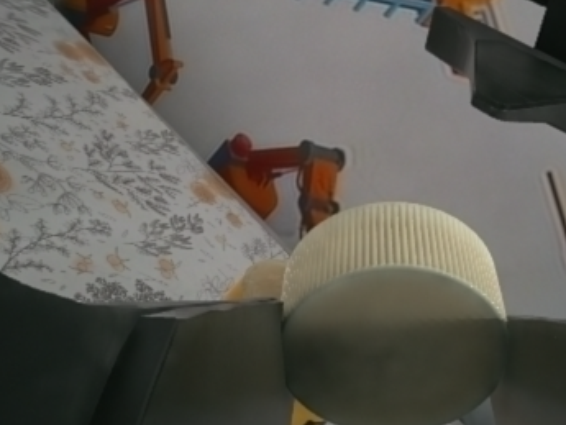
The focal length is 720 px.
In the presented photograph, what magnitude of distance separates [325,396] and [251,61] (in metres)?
0.718

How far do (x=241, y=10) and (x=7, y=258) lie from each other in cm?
42.1

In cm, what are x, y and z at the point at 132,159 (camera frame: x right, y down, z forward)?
(-13.1, -4.8, 65.4)

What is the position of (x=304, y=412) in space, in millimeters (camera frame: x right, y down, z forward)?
(8, 70, 260)

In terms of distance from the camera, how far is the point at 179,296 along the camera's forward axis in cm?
55.0

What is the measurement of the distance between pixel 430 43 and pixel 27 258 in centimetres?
29.5

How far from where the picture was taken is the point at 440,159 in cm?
71.5

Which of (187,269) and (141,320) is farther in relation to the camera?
(187,269)

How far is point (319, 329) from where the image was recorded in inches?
3.56

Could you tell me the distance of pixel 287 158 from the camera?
2.577ft

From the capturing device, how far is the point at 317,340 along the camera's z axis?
9.1 cm

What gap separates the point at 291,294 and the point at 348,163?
672 millimetres

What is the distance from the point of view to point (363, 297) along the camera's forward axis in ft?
0.285

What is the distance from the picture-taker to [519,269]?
27.48 inches

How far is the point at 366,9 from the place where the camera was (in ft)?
2.381

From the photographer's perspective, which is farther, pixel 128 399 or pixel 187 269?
pixel 187 269

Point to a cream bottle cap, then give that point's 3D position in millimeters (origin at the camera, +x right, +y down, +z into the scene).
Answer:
(383,327), at (12, 14, 89)
